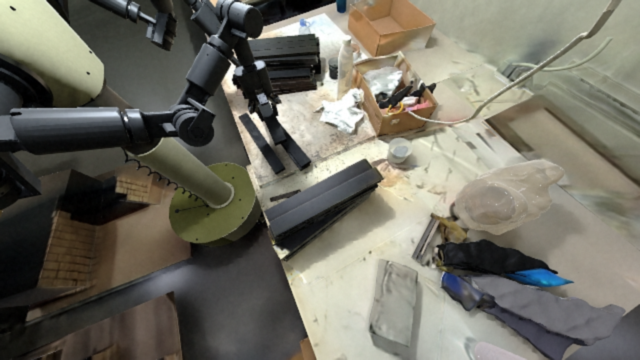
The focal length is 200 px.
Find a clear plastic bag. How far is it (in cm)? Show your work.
Pixel: (489, 210)
Opposite edges: (500, 167), (524, 222)
Apparent size = √((524 - 500)² + (222 - 167)²) = 60 px
True size ≈ 17.5 cm
Distance = focal length × true size / apparent size = 200 × 17.5 / 60 = 58.3 cm
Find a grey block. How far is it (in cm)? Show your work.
Pixel: (397, 287)
Opposite edges: (374, 299), (414, 306)
Apparent size = √((414 - 374)² + (306 - 299)²) = 41 px
True size ≈ 11.2 cm
Distance = focal length × true size / apparent size = 200 × 11.2 / 41 = 54.6 cm
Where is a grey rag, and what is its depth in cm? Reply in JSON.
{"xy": [535, 307], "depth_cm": 54.3}
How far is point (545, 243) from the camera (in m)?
0.656
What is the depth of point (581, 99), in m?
0.811
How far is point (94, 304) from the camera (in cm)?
141.0
